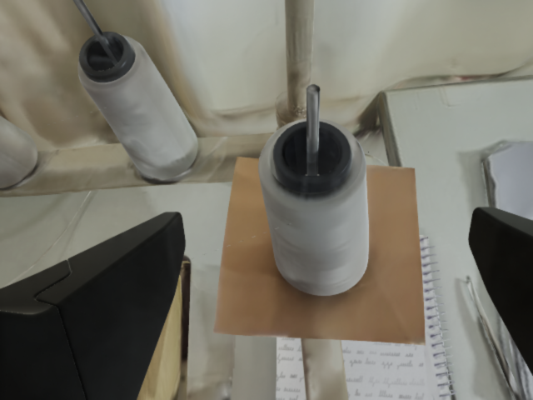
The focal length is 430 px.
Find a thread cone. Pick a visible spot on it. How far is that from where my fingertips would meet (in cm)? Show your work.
Where the fingertips would meet: pixel (323, 229), depth ~ 11.1 cm
Thread cone: pixel (322, 201), depth ~ 15.8 cm
Forward = object depth - fingertip depth = 15.8 - 11.1 = 4.7 cm
Right of the fingertips ~ 0.6 cm
Down from the fingertips ~ -0.7 cm
Total distance = sqrt(forward**2 + right**2 + down**2) = sqrt(4.7**2 + 0.6**2 + (-0.7)**2) = 4.8 cm
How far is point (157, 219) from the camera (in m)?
0.102
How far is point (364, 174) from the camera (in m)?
0.164
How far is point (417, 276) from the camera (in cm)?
24.9
